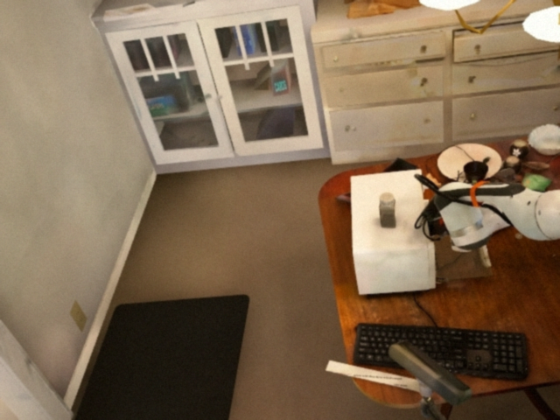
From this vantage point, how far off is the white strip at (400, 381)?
1.63 m
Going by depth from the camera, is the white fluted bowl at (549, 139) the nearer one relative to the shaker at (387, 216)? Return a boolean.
false
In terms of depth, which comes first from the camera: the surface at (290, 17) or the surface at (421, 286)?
the surface at (421, 286)
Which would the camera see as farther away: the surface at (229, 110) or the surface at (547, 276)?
the surface at (229, 110)
